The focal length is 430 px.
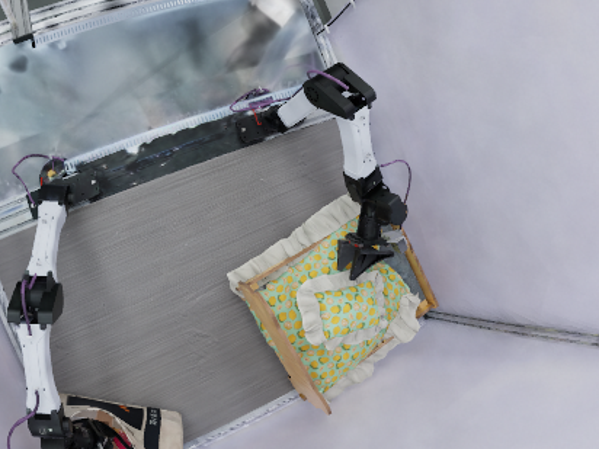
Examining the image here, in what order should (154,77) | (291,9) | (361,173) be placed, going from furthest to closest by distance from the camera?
(291,9)
(154,77)
(361,173)

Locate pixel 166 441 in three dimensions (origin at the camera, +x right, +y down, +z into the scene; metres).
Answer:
(-0.336, 0.545, 0.963)

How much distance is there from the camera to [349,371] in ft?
3.898

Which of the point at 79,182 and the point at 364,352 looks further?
the point at 364,352

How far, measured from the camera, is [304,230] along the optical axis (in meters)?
1.186

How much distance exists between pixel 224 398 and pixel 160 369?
0.646 feet

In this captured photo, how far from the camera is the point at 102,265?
105.3 cm

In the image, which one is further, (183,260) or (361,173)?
(183,260)

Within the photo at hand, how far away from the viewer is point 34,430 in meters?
0.664

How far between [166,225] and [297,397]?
626mm

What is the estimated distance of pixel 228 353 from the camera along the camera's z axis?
1.160 metres

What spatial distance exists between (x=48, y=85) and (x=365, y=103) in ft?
2.796

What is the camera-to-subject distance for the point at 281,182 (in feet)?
4.064

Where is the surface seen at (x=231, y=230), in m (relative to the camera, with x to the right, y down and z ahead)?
(-0.185, 0.017, 1.182)

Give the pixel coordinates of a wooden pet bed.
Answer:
(278, 333)

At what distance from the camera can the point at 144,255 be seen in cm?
109.5

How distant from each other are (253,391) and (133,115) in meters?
0.836

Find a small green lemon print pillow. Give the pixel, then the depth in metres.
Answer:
[326,297], 1.055 metres

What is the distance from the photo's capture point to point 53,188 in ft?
2.898
